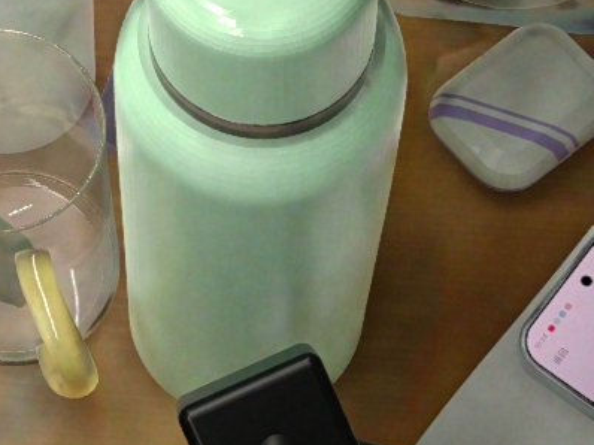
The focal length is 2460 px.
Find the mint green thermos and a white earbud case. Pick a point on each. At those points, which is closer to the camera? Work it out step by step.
Mint green thermos: pixel (264, 271), depth ≈ 71.6 cm
White earbud case: pixel (548, 75), depth ≈ 86.7 cm
Comparison: 71.6 < 86.7
Answer: mint green thermos
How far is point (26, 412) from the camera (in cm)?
84.1
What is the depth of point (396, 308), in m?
0.854
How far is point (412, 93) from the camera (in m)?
0.889
